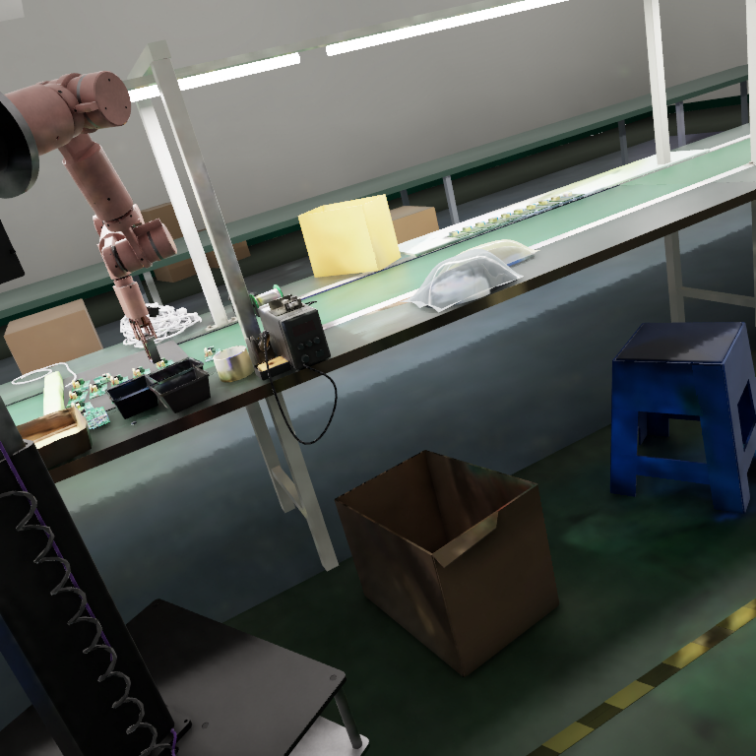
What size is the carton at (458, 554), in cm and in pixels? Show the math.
True size ≈ 52.0 cm
Edges: (407, 459), (507, 644)
Size in pixels = √((507 − 407)² + (644 − 459)²) = 210 px
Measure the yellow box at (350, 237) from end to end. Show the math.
True size ≈ 31.7 cm
Edges: (307, 249), (393, 227)
Size in pixels = √((393 − 307)² + (249 − 227)²) = 89 px
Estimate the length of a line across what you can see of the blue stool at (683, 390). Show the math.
True size ≈ 44.8 cm
Edges: (683, 323), (683, 481)
Size in pixels = 481 − 323 = 158 px
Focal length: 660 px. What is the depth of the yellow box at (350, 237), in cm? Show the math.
Depth = focal length × true size / size in pixels = 660 × 31.7 / 89 = 235.1 cm
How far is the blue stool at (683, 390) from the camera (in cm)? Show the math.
Depth = focal length × true size / size in pixels = 660 × 44.8 / 158 = 187.1 cm
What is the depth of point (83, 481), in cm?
298.5
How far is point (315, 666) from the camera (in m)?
1.197
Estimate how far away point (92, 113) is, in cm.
105.9
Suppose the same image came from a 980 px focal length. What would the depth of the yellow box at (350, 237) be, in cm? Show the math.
Depth = focal length × true size / size in pixels = 980 × 31.7 / 89 = 349.1 cm
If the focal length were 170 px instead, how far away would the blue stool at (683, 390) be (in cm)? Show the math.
Depth = focal length × true size / size in pixels = 170 × 44.8 / 158 = 48.2 cm
